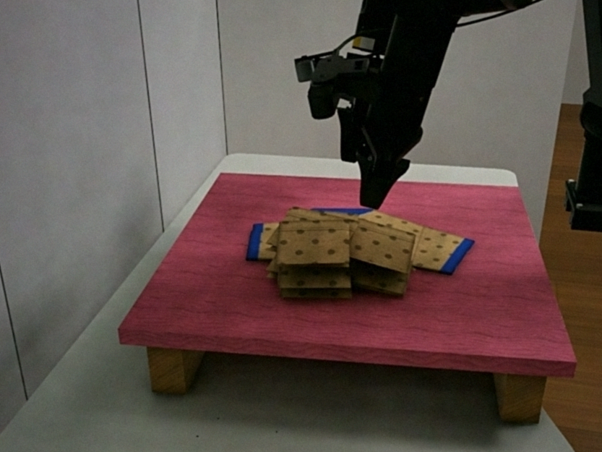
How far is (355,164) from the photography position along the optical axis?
1.45 meters

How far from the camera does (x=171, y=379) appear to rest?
0.80 metres

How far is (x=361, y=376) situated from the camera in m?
0.83

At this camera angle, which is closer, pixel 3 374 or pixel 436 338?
pixel 436 338

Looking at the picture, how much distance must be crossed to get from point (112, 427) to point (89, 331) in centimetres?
19.4

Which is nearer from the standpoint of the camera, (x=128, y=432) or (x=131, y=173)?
(x=128, y=432)

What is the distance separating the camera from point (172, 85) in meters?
1.20

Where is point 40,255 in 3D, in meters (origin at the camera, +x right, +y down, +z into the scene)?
(-0.312, 0.036, 0.862)

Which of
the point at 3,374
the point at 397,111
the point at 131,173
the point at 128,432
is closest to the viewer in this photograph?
the point at 397,111

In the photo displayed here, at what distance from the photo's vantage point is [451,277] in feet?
2.77

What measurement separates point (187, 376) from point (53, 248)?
24.1cm

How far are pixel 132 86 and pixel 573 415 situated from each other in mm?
1437

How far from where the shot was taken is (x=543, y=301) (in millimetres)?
794

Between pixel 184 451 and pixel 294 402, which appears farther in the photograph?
pixel 294 402

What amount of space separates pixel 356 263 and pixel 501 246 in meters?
0.21

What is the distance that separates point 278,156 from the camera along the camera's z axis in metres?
1.50

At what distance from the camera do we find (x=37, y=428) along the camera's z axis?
0.76m

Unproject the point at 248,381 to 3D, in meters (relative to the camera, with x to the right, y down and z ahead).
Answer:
(-0.061, 0.180, 0.828)

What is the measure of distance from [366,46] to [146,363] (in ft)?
1.59

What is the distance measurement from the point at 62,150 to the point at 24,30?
155 mm

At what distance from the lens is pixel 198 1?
4.293ft

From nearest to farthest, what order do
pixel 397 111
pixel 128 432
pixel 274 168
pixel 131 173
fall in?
pixel 397 111, pixel 128 432, pixel 131 173, pixel 274 168

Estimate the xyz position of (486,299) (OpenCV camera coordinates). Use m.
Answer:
(0.209, 0.083, 0.798)
